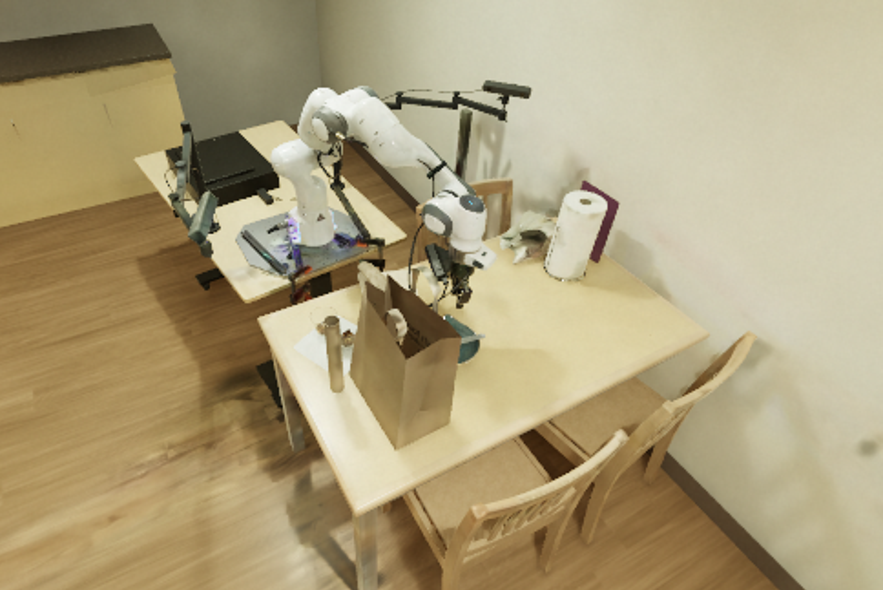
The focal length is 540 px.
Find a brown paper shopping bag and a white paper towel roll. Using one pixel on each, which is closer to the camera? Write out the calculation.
Brown paper shopping bag: at (411, 400), depth ≈ 134.3 cm
White paper towel roll: at (582, 232), depth ≈ 180.6 cm
Depths: 134.3 < 180.6
Closer: brown paper shopping bag
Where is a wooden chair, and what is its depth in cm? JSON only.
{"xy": [497, 497], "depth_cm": 169.4}
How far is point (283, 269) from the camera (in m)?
1.91
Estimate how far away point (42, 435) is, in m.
2.34
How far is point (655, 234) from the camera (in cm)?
191.9
